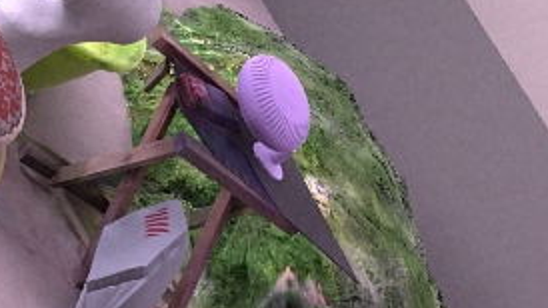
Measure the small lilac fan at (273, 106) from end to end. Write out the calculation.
Physical size ≈ 16.7 cm
Opposite edges: (257, 56), (290, 155)
Apparent size = √((290 - 257)² + (155 - 56)²) = 104 px
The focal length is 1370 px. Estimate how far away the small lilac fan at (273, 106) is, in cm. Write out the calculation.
Distance = focal length · physical size / apparent size = 1370 · 16.7 / 104 = 220.0 cm
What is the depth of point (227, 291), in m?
2.487
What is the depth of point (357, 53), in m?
3.920
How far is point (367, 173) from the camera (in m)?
2.938
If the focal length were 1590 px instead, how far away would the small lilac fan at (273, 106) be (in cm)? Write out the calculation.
Distance = focal length · physical size / apparent size = 1590 · 16.7 / 104 = 255.3 cm
